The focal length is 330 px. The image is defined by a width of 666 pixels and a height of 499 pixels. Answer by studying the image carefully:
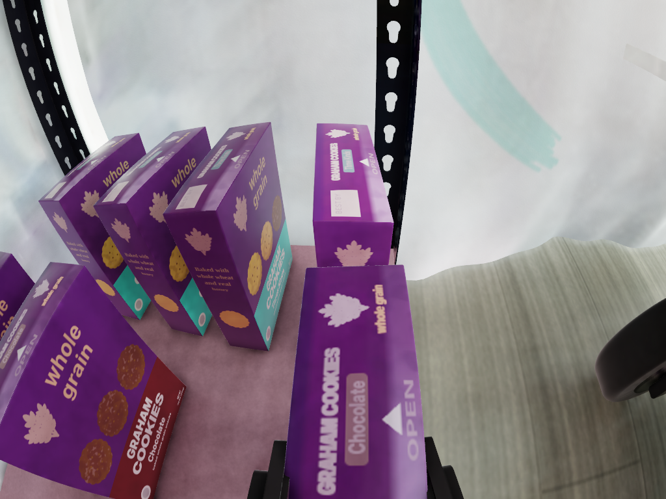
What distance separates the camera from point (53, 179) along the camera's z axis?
338mm

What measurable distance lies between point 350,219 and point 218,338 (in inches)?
9.67

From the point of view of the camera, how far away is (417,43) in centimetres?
22.7

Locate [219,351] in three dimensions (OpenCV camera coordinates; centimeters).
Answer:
(-12.4, 11.2, 33.3)

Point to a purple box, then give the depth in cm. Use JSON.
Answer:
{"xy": [352, 407], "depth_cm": 10.1}

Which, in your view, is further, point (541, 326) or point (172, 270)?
point (541, 326)

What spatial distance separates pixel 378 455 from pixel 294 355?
25.3cm

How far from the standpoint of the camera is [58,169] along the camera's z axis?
347 millimetres

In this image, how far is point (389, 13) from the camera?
0.769 feet

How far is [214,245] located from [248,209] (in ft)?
0.157

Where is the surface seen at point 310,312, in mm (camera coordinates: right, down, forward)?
(-9, 26, 133)

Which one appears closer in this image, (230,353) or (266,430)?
(266,430)

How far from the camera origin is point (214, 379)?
1.017 feet

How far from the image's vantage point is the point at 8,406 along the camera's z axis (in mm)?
98

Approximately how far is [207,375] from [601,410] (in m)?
0.523

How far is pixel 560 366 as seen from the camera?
375mm

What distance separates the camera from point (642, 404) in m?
0.300

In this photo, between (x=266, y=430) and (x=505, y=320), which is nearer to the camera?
(x=266, y=430)
